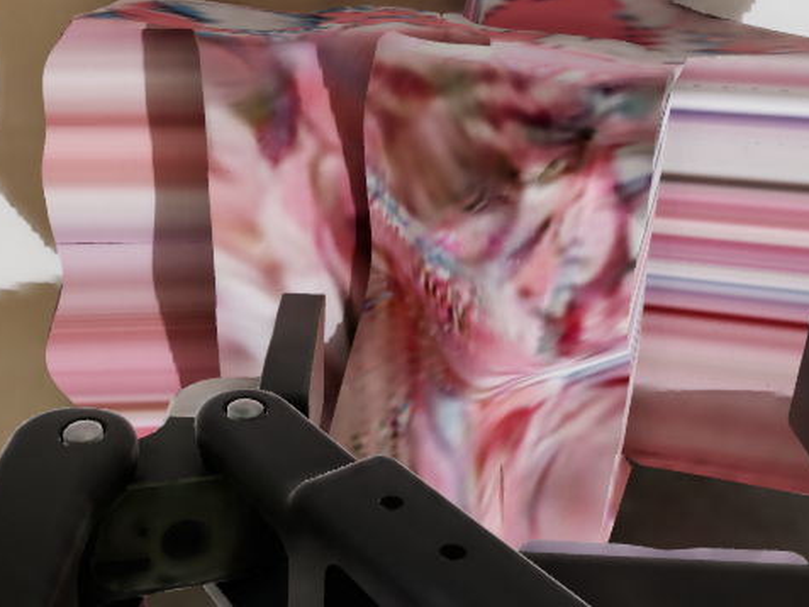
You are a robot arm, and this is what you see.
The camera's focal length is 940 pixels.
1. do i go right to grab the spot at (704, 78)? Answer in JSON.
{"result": true}
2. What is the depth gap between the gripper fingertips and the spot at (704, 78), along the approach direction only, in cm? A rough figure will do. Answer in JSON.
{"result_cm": 7}
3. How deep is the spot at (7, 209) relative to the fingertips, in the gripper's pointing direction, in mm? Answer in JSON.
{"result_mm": 138}
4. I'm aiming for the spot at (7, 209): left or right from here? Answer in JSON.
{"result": "left"}
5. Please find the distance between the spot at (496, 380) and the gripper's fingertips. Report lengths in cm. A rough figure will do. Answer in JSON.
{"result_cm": 2}
